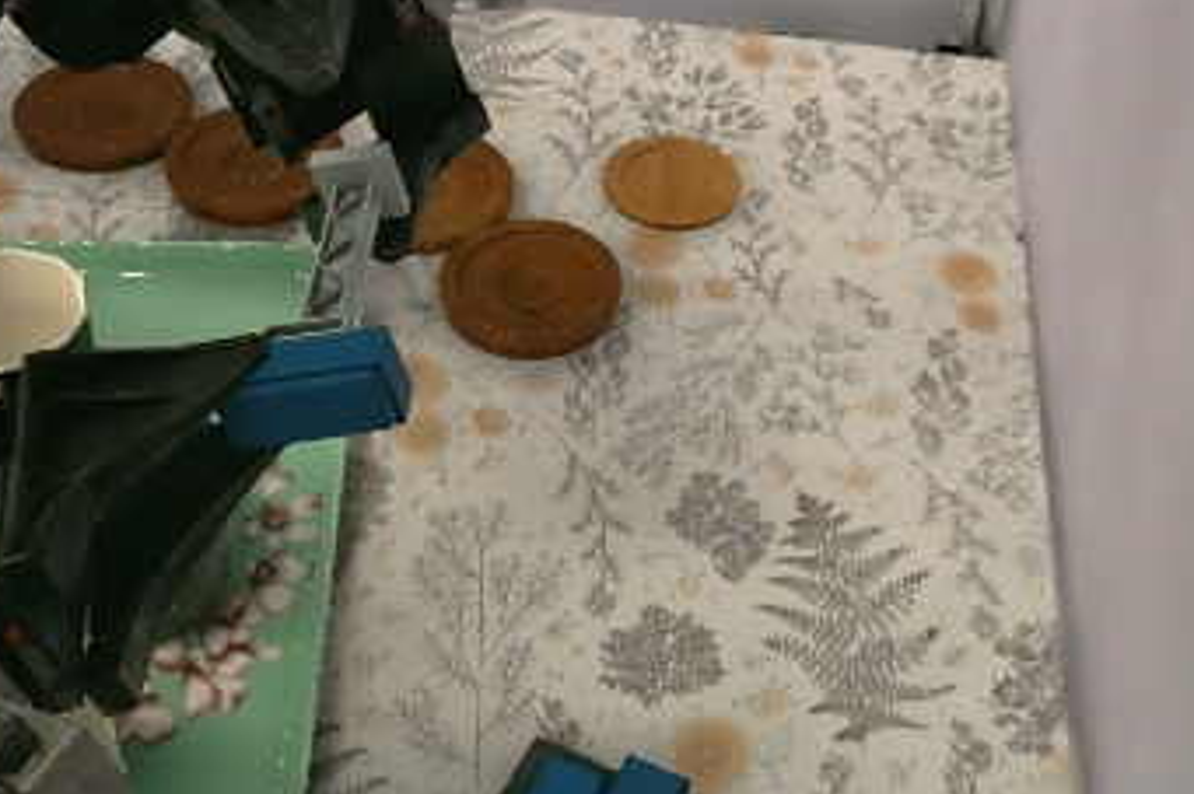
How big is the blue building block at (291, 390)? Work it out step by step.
Real size ≈ 6.2 cm
Opposite edges: (227, 400), (407, 374)
Apparent size = √((407 − 227)² + (400 − 374)²) = 182 px
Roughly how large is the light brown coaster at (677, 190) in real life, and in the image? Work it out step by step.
Real size ≈ 9.1 cm
Opposite edges: (603, 183), (742, 183)
Apparent size = 742 − 603 = 139 px
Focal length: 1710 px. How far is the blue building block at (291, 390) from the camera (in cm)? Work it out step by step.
Distance from the camera = focal length × real size ÷ apparent size = 1710 × 6.2 ÷ 182 = 58.3 cm
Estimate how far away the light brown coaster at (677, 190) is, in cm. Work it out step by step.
Distance from the camera = focal length × real size ÷ apparent size = 1710 × 9.1 ÷ 139 = 111.9 cm
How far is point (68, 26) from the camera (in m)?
0.812
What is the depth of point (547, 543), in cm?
90.6
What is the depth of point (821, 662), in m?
0.875
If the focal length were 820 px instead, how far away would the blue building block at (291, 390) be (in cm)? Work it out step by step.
Distance from the camera = focal length × real size ÷ apparent size = 820 × 6.2 ÷ 182 = 27.9 cm
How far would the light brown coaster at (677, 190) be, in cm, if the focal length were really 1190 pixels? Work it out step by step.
Distance from the camera = focal length × real size ÷ apparent size = 1190 × 9.1 ÷ 139 = 77.9 cm
